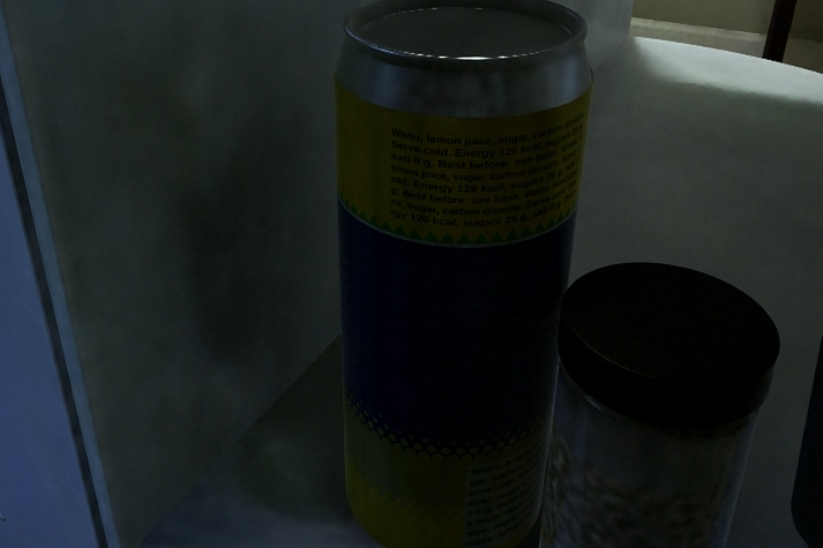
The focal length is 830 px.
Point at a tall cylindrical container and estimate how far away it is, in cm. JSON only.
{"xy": [503, 122], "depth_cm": 16.0}
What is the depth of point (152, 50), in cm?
19.7
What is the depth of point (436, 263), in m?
0.18
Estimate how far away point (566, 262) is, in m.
0.19
